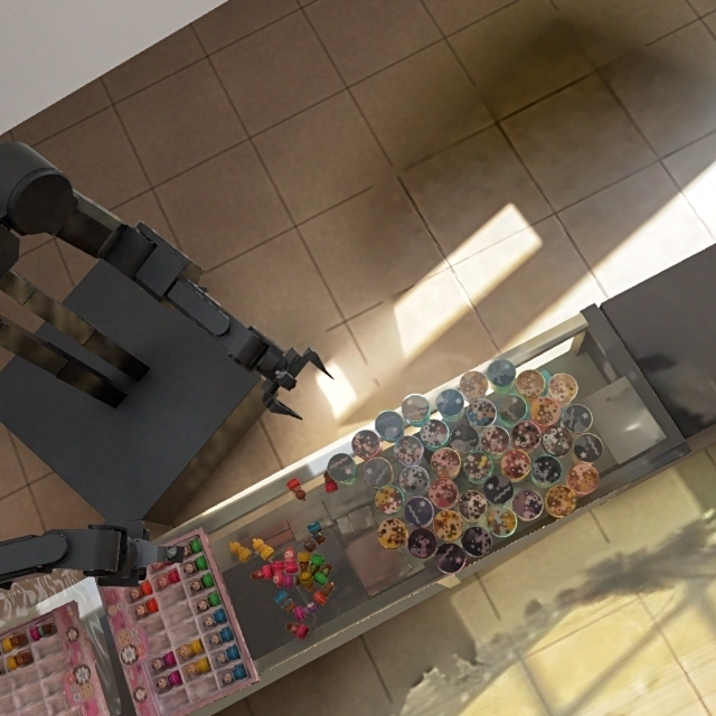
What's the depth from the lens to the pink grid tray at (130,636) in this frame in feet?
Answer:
approximately 4.9 ft
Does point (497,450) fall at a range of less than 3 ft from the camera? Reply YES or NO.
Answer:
NO
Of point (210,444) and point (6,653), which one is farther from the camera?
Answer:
point (210,444)
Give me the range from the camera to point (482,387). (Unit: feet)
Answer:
approximately 4.9 ft
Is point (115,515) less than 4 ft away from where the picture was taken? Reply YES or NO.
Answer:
NO
